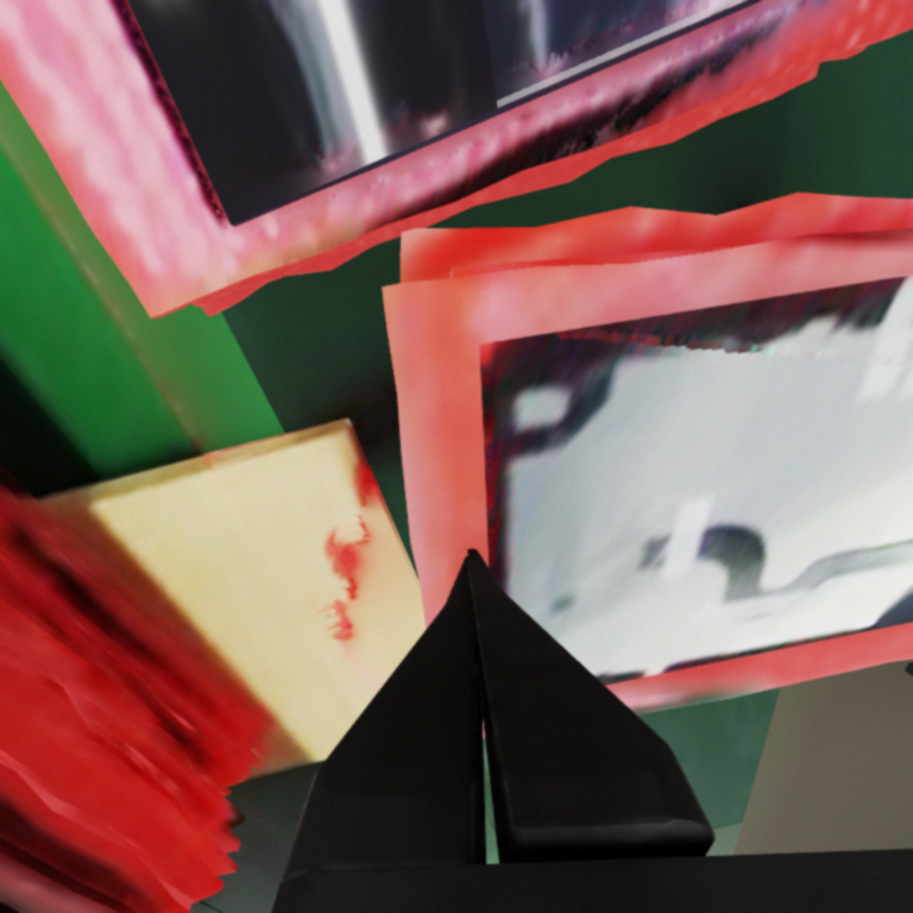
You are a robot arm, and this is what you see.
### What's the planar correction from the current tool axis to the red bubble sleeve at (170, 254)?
To center the red bubble sleeve at (170, 254) on the tool axis, the gripper moves 9.5 cm left and 10.0 cm up.

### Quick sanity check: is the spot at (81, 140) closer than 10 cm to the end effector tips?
nope

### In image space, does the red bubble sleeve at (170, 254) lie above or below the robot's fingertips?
In the image, the red bubble sleeve at (170, 254) is above the robot's fingertips.

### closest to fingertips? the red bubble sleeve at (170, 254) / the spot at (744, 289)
Pretty sure it's the spot at (744, 289).

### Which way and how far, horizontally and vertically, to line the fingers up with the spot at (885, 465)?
Move 14.4 cm right and 3.5 cm up to align with the spot at (885, 465).

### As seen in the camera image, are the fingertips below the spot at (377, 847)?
Nope.

